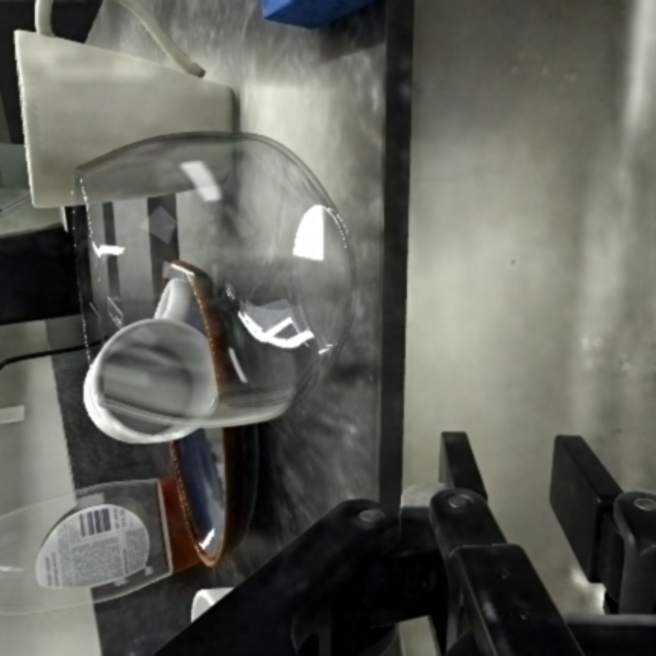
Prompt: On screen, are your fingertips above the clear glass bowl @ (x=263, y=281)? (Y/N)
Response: N.

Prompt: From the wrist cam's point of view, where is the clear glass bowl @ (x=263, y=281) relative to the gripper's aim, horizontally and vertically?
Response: 3.0 inches left / 1.8 inches up.

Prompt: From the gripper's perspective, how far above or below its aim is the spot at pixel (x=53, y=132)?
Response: 4.1 inches up.

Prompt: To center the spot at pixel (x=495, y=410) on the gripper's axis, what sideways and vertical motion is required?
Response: 0.6 inches right / 0.9 inches down.

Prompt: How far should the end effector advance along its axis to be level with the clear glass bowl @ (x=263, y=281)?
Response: 1.6 inches.

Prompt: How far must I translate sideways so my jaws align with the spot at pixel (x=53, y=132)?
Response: 8.0 inches left.

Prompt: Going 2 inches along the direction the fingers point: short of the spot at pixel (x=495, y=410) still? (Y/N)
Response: Y.

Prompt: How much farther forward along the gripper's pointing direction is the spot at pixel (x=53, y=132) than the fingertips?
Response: 6.3 inches.

